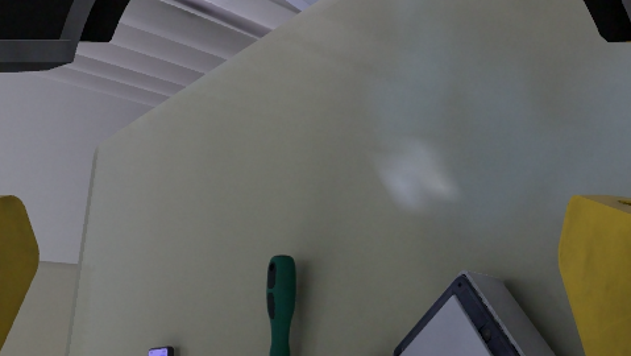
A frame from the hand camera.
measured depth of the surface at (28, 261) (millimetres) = 106
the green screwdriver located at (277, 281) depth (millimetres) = 549
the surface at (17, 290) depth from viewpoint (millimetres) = 103
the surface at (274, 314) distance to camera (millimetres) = 547
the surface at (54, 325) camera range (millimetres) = 1739
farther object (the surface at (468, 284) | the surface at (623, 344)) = surface at (468, 284)
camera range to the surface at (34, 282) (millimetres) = 1732
